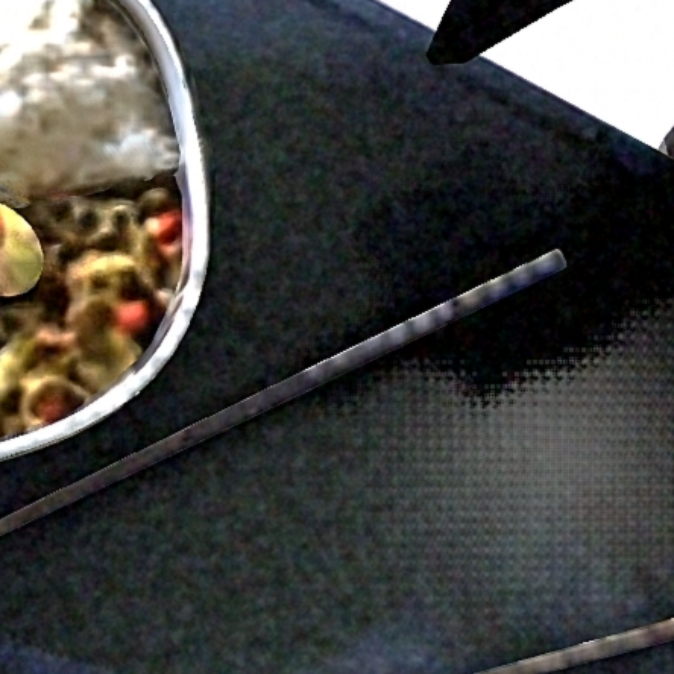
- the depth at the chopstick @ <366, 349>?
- 16.3 in.
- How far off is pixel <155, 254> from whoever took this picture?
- 15.5 in.
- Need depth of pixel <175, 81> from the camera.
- 15.7 in.
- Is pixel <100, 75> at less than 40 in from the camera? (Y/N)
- Y.
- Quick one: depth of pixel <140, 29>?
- 16.2 in.
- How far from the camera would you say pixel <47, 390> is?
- 14.8 in.
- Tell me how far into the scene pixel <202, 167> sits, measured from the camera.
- 15.1 in.
